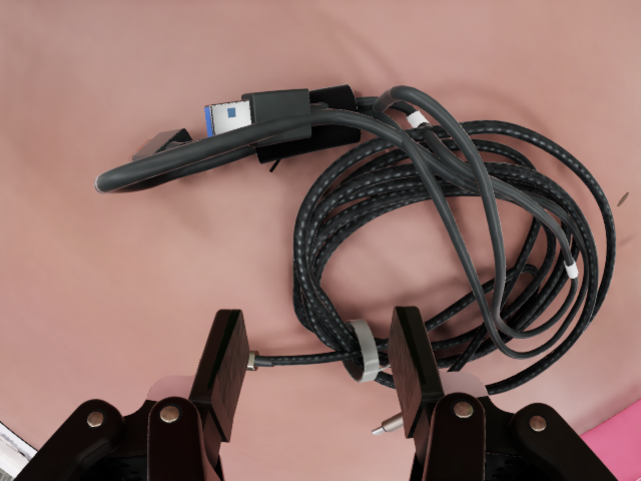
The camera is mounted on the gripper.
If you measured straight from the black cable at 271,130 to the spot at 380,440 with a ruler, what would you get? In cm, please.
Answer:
22.4
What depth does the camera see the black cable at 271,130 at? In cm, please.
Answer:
8.3
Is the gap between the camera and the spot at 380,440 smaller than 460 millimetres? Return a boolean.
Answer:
True
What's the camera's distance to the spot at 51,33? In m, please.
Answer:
0.086
